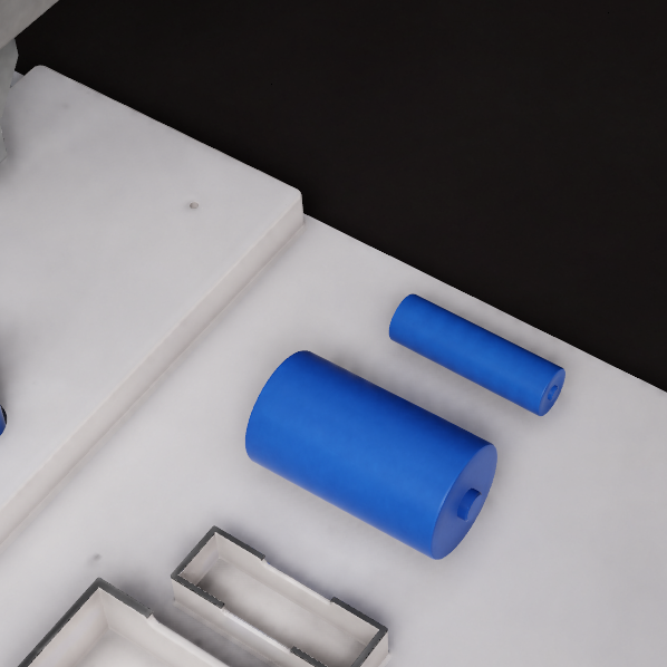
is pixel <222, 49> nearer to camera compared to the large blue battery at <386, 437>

no

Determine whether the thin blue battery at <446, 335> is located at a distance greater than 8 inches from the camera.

yes

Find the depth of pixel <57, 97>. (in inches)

22.8 inches

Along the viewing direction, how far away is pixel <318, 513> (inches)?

19.4 inches

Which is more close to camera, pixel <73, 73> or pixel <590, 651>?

pixel <590, 651>

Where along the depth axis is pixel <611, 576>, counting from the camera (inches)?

18.8 inches

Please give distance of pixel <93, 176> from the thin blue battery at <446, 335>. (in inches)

4.8 inches

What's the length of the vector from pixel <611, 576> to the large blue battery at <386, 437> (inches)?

2.7 inches

